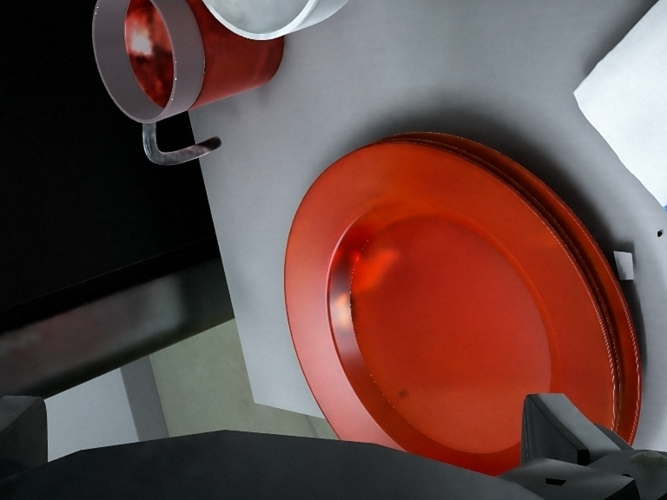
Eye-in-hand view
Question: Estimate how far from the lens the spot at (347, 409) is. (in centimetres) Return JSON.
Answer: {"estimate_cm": 68.2}

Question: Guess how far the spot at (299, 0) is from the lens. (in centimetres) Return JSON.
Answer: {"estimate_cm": 60.5}

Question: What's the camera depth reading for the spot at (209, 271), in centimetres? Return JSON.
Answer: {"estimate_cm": 83.9}

